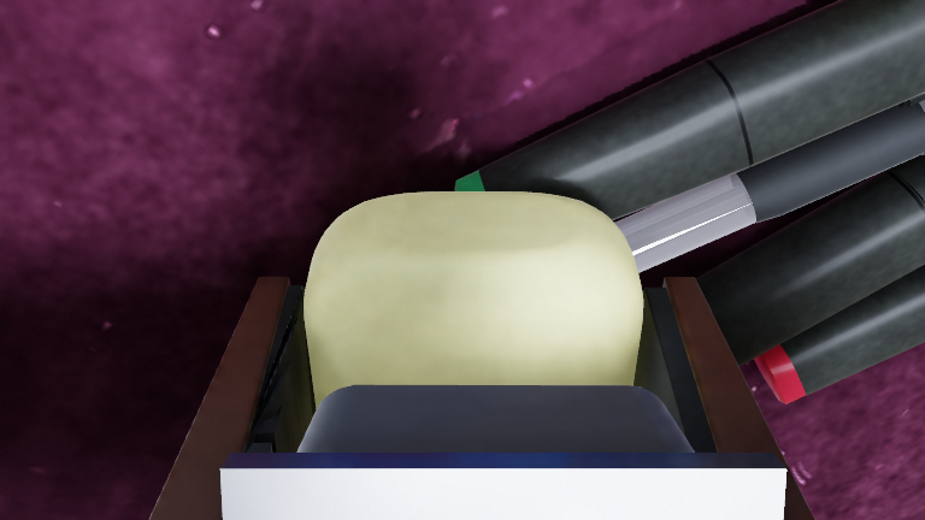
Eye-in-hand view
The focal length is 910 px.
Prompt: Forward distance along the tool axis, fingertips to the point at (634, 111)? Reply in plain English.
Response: The along-axis distance from the fingertips to the point at (634, 111) works out to 1.6 centimeters.

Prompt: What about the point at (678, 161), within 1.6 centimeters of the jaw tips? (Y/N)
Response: N

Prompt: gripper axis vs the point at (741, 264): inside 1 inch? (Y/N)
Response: N

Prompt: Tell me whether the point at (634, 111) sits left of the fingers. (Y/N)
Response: N

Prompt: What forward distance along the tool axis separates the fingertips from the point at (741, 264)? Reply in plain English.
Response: In the pointing direction, the distance still to close between the jaws and the point at (741, 264) is 2.2 centimeters.

